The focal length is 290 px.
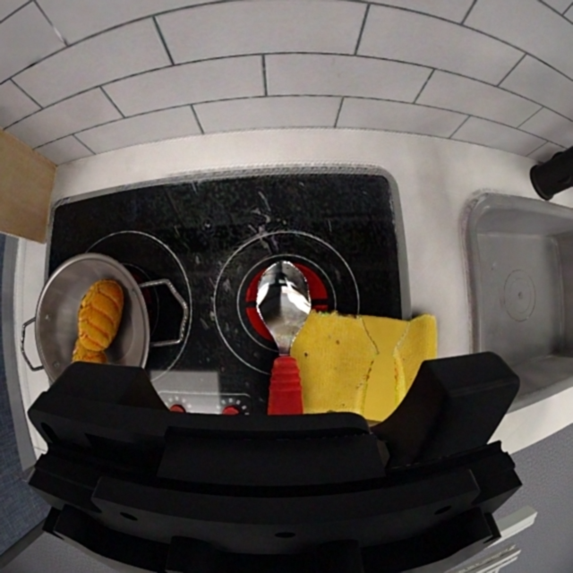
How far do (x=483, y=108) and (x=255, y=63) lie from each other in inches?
6.27

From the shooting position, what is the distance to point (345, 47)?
11.3cm

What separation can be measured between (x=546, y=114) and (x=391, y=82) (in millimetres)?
134

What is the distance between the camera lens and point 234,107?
6.49 inches

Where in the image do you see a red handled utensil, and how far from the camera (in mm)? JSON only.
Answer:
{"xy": [286, 308], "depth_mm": 172}

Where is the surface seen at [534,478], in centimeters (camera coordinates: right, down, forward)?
(115.4, 89.2, 76.8)

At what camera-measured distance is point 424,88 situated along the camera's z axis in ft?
0.454

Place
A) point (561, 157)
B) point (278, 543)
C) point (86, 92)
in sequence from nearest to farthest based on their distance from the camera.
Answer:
1. point (278, 543)
2. point (86, 92)
3. point (561, 157)

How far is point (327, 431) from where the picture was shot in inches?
1.40

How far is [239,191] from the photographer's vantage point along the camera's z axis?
0.183m

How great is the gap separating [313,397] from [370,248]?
0.101 metres

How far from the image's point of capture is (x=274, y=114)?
17.5cm

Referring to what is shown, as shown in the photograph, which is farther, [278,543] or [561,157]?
[561,157]

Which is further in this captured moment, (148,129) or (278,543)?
(148,129)

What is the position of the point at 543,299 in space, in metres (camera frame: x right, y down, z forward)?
(0.307, 0.015, 0.249)

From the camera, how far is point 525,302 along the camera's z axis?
0.813 ft

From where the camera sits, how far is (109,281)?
163 mm

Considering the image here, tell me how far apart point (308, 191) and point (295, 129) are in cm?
5.4
